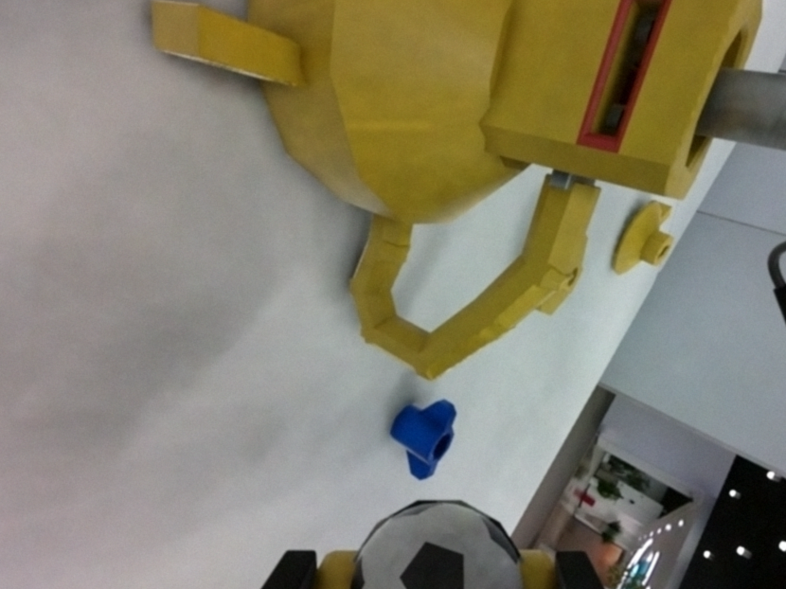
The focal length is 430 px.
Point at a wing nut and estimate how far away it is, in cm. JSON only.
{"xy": [434, 430], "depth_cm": 18.3}
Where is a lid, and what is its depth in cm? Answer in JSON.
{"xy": [653, 250], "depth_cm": 38.7}
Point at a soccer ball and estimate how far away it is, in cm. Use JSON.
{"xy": [418, 584], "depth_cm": 8.7}
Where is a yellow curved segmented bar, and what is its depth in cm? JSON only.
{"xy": [555, 235], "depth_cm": 8.7}
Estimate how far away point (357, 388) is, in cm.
15.8
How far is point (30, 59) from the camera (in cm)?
6.1
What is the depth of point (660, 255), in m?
0.400
